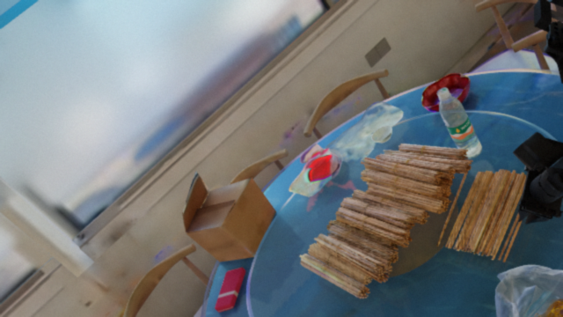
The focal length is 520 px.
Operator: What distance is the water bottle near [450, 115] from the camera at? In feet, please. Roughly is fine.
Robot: 5 feet
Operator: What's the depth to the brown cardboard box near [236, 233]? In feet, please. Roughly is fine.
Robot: 6 feet
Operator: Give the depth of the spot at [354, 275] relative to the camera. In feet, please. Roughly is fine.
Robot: 5 feet
